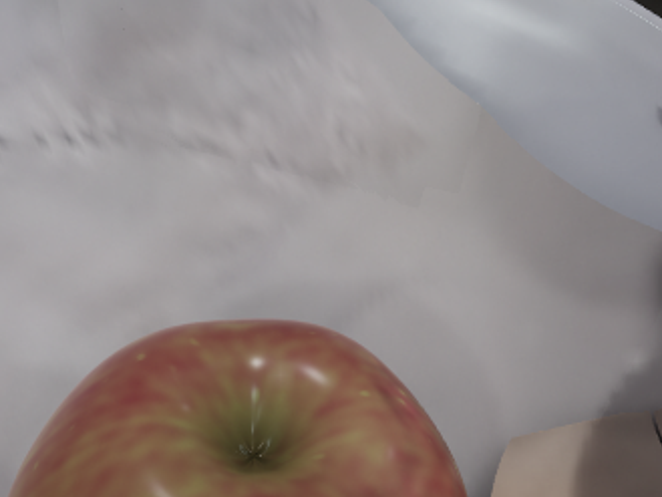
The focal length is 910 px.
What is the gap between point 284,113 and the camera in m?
0.201

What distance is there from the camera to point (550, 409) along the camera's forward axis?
0.197 metres

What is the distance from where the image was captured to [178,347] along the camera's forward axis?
0.456 ft

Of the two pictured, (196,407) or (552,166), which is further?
(552,166)

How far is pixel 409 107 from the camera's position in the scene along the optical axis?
8.01 inches

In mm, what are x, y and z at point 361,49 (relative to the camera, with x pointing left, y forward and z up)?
(-7, 201, 43)

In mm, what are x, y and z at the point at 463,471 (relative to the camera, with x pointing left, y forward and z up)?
(-29, 199, -49)

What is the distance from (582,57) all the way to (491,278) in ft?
0.175

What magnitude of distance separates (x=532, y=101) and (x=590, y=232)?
3.2 cm

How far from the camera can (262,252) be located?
0.202 metres

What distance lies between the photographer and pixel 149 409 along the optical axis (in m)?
0.130

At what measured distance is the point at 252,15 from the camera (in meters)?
0.196

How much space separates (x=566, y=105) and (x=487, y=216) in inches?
1.20

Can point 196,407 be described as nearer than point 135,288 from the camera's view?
Yes

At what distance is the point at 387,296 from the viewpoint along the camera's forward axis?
20.5 cm

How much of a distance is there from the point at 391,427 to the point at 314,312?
0.073 meters

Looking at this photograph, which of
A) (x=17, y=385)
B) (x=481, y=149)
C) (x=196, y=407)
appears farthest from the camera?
(x=481, y=149)

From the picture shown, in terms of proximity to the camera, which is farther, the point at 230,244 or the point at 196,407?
the point at 230,244

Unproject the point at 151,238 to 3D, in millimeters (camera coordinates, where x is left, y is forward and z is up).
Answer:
(38, 196, 2)

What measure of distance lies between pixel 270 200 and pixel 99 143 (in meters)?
0.038

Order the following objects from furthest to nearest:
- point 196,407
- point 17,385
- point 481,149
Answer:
point 481,149 > point 17,385 > point 196,407

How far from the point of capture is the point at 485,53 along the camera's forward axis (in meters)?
0.206
